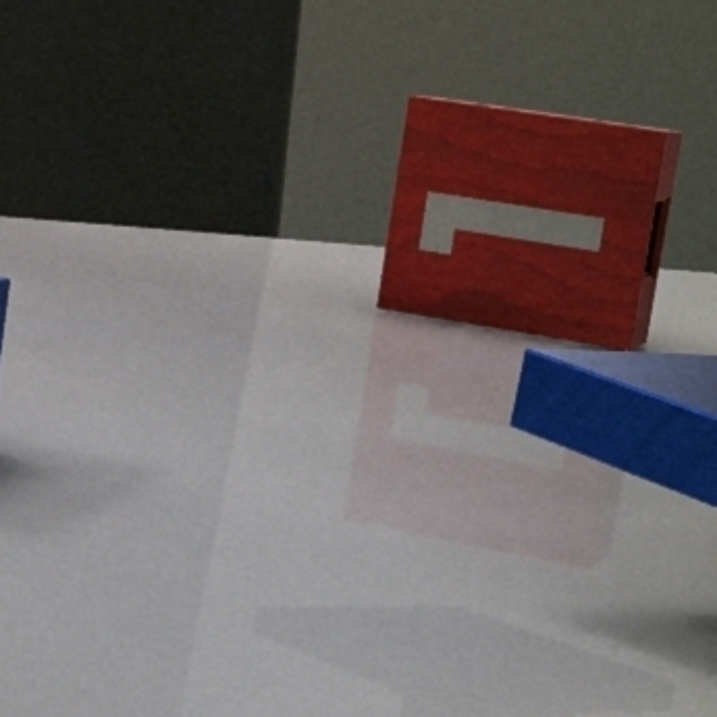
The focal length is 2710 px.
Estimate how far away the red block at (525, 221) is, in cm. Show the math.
Real span ≈ 5.1 cm
Edge pixels: (393, 201), (662, 242)
Apparent span = √((662 - 393)² + (242 - 201)²) = 272 px
Depth = focal length × real span / apparent span = 2710 × 5.1 / 272 = 50.8 cm
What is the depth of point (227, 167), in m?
0.901
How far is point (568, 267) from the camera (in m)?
0.495
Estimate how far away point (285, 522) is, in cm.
28.1
